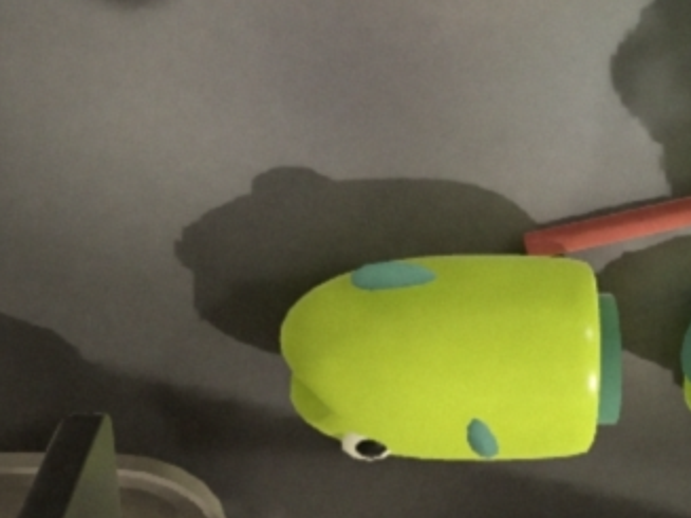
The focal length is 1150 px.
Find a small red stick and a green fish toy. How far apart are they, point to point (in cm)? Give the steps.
Small red stick: pixel (687, 216), depth ≈ 24.2 cm
Green fish toy: pixel (472, 362), depth ≈ 22.5 cm
Gap across the image ≈ 5.5 cm
Depth gap = 24.2 − 22.5 = 1.7 cm
Distance = √(gap across the image² + depth gap²) = √(5.5² + 1.7²) = 5.8 cm
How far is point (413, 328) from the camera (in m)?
0.226
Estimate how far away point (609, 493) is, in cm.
29.8
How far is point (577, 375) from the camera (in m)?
0.225
